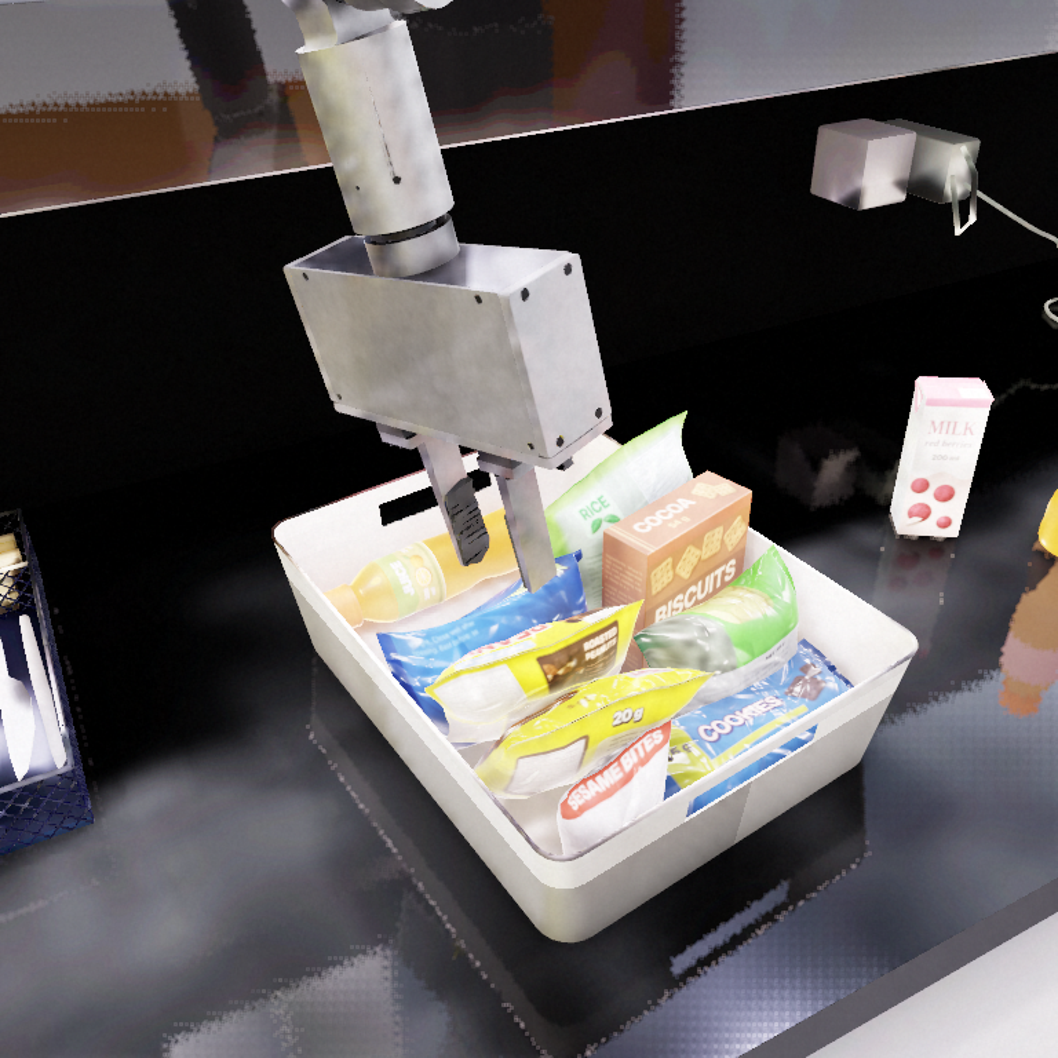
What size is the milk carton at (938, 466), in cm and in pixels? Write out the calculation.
Real size: about 12.5 cm
Edges: (925, 535), (957, 377)
Size in the image = sqrt((957 - 925)^2 + (535 - 377)^2) = 161 px
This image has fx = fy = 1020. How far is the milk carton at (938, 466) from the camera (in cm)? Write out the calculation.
Depth = focal length * real size / size in the image = 1020 * 12.5 / 161 = 79.2 cm
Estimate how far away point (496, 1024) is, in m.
0.479
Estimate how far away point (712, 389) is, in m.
1.030
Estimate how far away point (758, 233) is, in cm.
108.4
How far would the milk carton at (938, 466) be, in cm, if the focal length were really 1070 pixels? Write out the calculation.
Depth = focal length * real size / size in the image = 1070 * 12.5 / 161 = 83.1 cm
